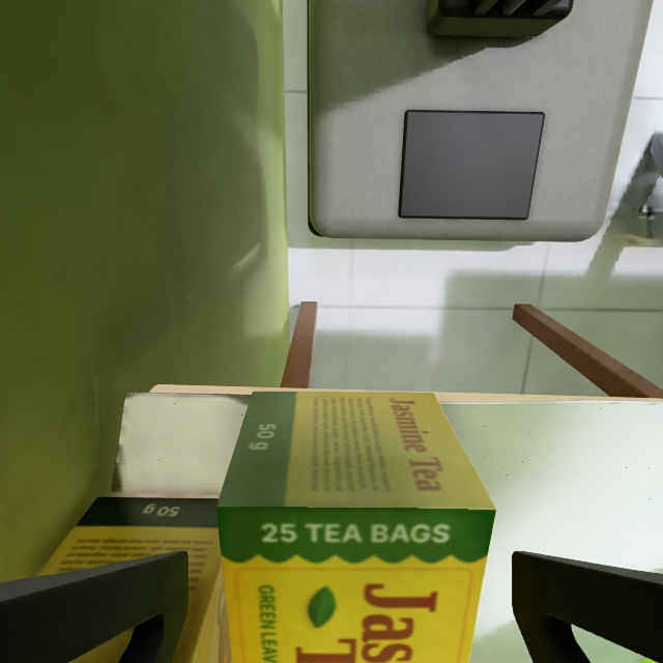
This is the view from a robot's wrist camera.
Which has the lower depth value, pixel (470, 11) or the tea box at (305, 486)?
The tea box at (305, 486)
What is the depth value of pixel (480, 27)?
Approx. 552 millimetres
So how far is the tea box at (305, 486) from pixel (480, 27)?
Approx. 649 millimetres
